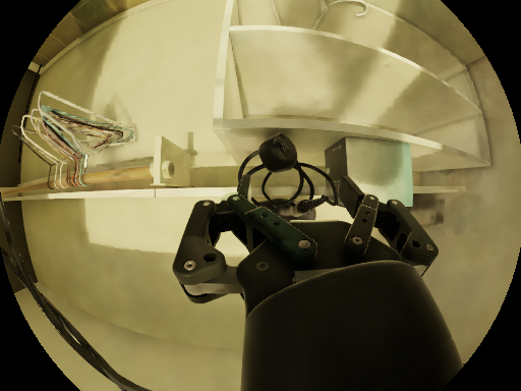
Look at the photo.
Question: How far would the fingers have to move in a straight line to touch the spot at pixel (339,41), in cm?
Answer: 28.1 centimetres.

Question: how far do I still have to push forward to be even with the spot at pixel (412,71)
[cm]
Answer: 19.2 centimetres along the approach axis.

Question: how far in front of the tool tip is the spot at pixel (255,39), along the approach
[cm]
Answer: Around 18.1 centimetres forward.

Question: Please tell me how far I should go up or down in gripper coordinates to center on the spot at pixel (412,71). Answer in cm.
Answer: It's 19.2 centimetres up in the gripper's frame.

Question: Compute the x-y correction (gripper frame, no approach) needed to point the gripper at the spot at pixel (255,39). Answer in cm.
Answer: You'd move 4.5 centimetres to the left and 18.9 centimetres up.

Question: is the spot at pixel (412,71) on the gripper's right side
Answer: yes

